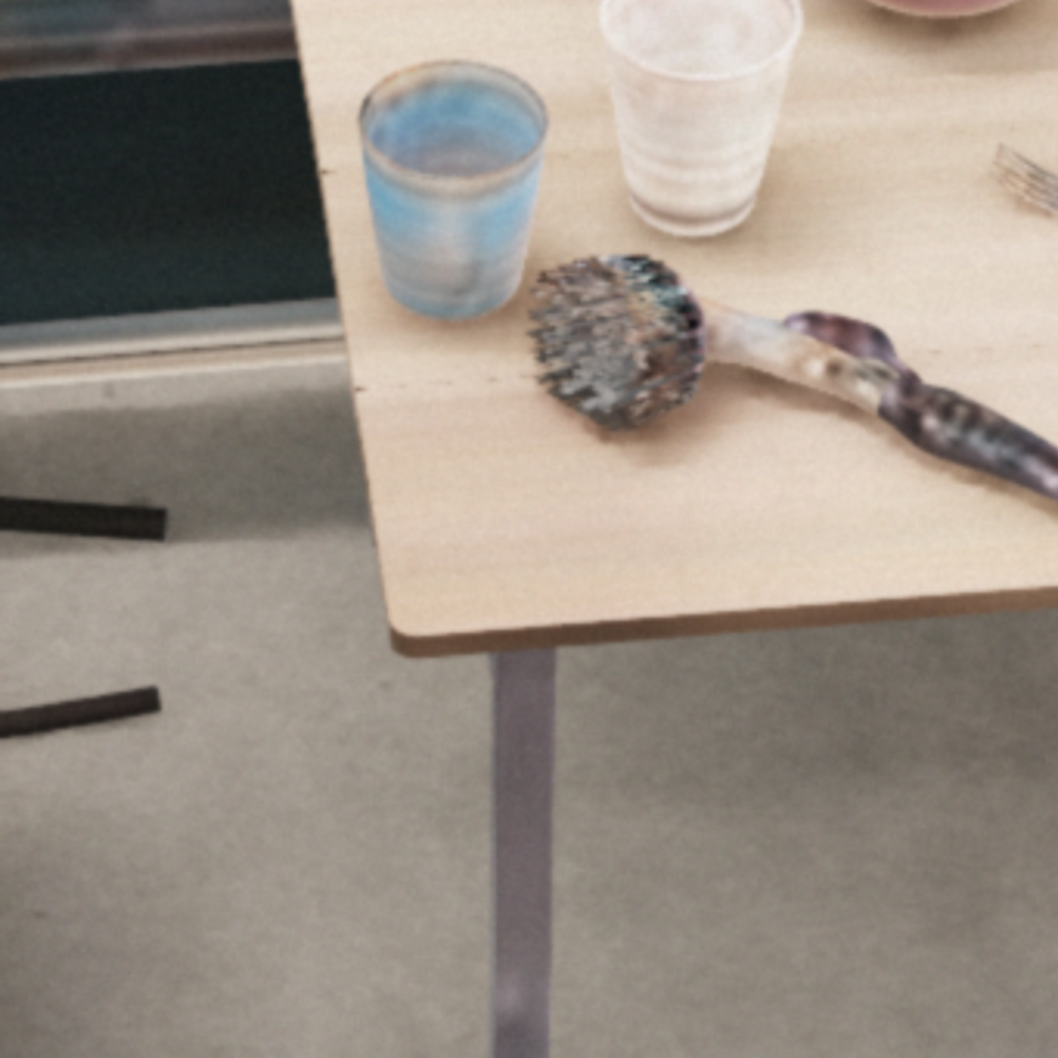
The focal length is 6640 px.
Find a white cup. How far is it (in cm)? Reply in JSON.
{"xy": [730, 20], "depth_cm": 295.7}
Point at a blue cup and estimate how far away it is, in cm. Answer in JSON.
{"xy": [429, 197], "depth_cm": 284.4}
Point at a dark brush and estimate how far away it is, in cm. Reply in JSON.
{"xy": [659, 367], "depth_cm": 282.9}
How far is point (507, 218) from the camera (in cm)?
286.6
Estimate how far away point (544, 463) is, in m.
2.835
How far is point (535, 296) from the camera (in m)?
2.855
